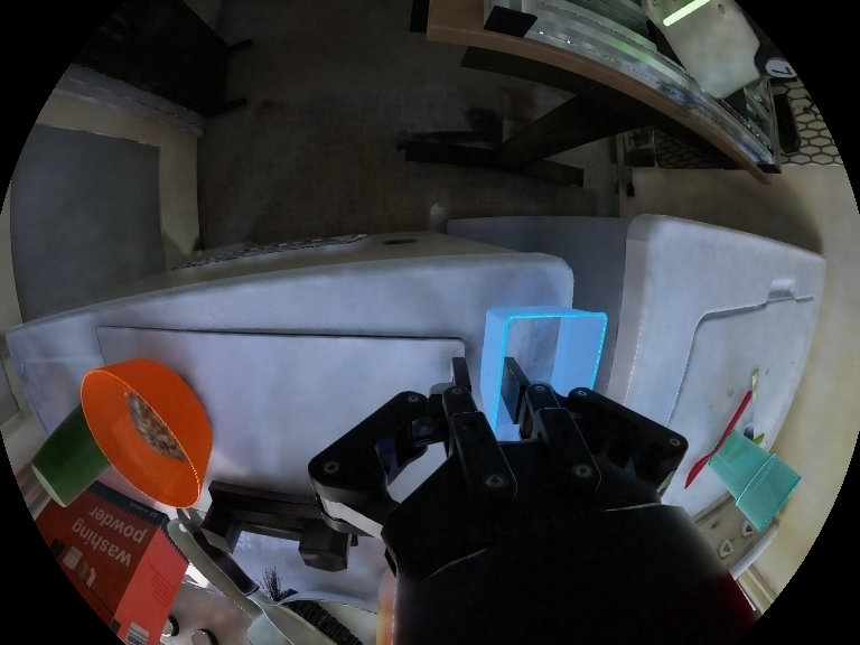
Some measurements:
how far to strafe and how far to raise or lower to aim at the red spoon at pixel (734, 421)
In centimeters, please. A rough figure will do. 37 cm right / 12 cm down
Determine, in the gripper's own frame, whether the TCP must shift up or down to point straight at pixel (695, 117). up
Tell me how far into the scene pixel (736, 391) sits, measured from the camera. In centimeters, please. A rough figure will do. about 24 cm
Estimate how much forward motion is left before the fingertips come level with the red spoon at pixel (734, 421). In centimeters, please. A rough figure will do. about 4 cm
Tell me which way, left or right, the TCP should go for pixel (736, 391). right
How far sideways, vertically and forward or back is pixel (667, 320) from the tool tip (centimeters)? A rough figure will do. 16 cm right / 2 cm up / 3 cm forward
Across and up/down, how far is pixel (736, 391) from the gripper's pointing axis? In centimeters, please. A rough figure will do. 35 cm right / 7 cm down
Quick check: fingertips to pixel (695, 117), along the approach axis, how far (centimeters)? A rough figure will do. about 12 cm
